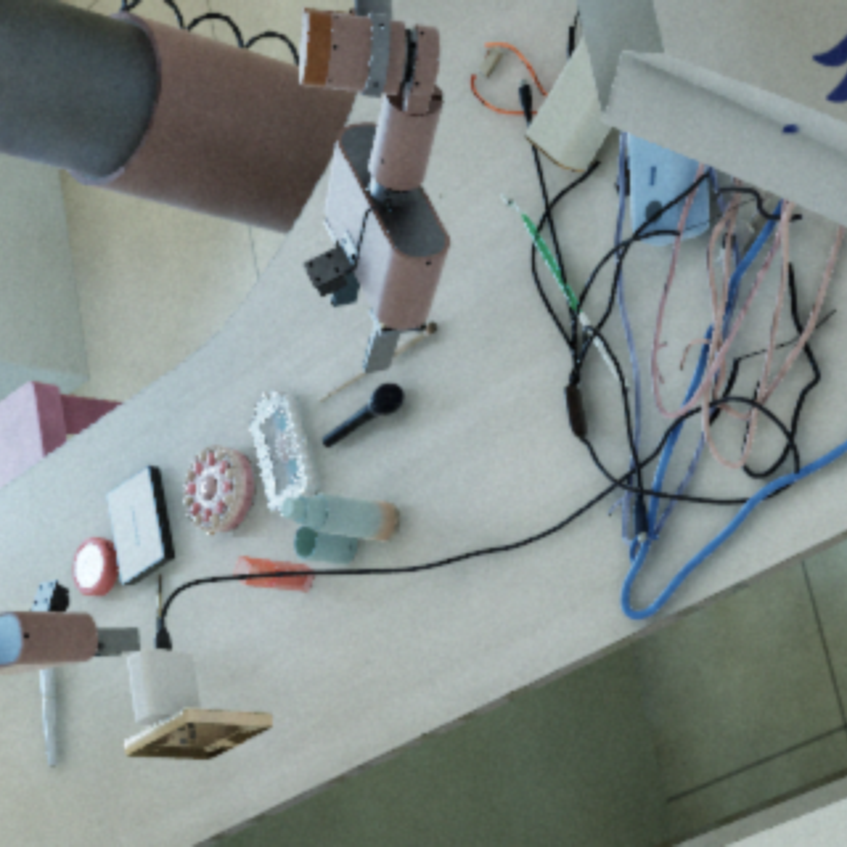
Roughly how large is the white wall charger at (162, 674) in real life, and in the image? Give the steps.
Real size ≈ 5.5 cm
Endpoints: (159, 648), (168, 716)
Size in pixels = √((168 - 159)² + (716 - 648)²) = 69 px
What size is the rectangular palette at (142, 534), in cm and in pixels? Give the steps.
Real size ≈ 10.1 cm
Endpoints: (132, 476), (149, 574)
Size in pixels = √((149 - 132)² + (574 - 476)²) = 99 px
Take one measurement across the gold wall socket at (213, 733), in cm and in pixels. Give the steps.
Real size ≈ 10.1 cm
Endpoints: (140, 733), (264, 733)
Size in pixels = 264 - 140 = 124 px
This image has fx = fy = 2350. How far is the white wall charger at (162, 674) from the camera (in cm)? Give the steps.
Depth = focal length × real size / size in pixels = 2350 × 5.5 / 69 = 187.3 cm
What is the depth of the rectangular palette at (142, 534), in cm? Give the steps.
Depth = focal length × real size / size in pixels = 2350 × 10.1 / 99 = 239.7 cm
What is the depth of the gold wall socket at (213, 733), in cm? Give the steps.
Depth = focal length × real size / size in pixels = 2350 × 10.1 / 124 = 191.4 cm
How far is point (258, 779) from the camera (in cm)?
213.1
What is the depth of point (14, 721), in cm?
240.7
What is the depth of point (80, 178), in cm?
235.5
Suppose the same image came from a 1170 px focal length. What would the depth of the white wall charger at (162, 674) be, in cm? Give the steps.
Depth = focal length × real size / size in pixels = 1170 × 5.5 / 69 = 93.3 cm
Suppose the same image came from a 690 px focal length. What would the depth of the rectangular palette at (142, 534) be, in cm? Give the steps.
Depth = focal length × real size / size in pixels = 690 × 10.1 / 99 = 70.4 cm
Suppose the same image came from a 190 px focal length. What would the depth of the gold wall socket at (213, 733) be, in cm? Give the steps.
Depth = focal length × real size / size in pixels = 190 × 10.1 / 124 = 15.5 cm
